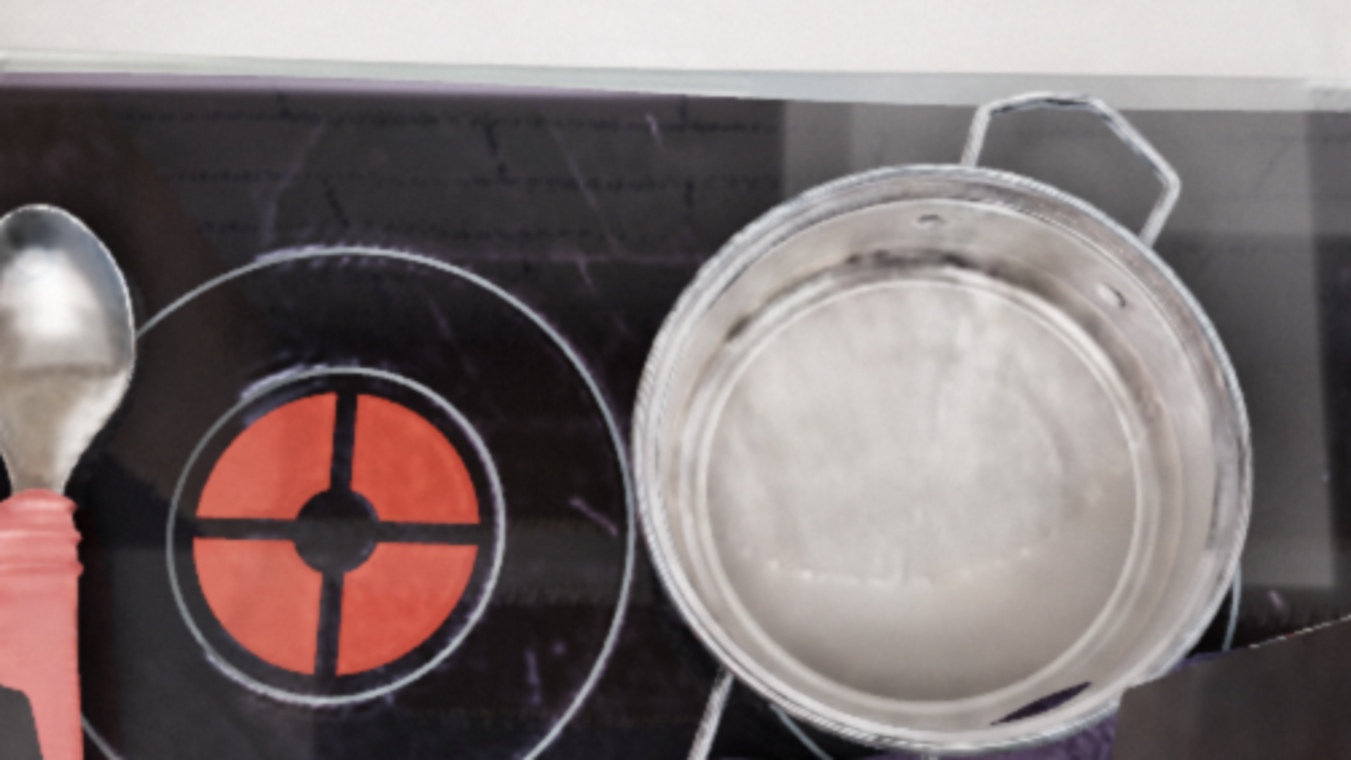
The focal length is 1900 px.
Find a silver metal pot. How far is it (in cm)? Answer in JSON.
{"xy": [860, 363], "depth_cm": 34.2}
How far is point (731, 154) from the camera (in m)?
0.355
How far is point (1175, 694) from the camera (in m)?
0.101
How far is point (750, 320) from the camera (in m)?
0.342
